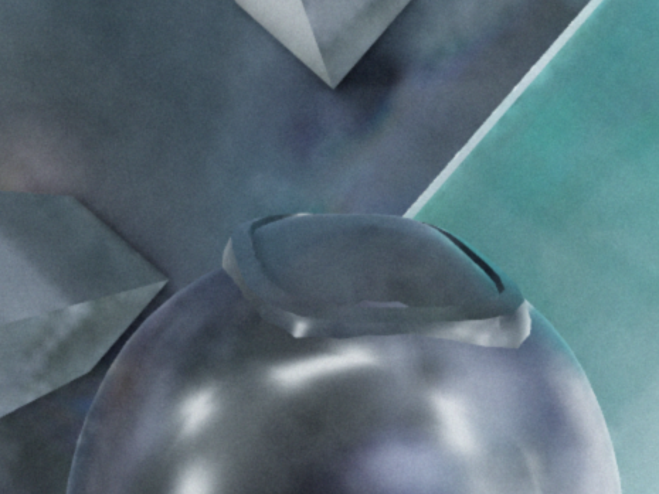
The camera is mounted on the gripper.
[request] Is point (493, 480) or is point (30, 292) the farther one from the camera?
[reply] Point (30, 292), it's more distant.
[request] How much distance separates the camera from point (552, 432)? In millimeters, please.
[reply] Roughly 108 millimetres.
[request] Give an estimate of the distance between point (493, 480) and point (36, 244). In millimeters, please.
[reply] Close to 722 millimetres.
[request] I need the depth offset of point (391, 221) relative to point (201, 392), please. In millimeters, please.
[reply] The gap is 25 millimetres.
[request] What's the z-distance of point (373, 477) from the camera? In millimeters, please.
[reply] Estimated at 98 millimetres.
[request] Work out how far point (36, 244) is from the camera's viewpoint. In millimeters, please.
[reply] Point (36, 244) sits about 772 millimetres away.
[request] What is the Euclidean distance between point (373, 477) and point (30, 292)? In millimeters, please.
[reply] ~606 millimetres
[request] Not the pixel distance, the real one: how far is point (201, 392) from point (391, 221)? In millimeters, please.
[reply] roughly 41 millimetres
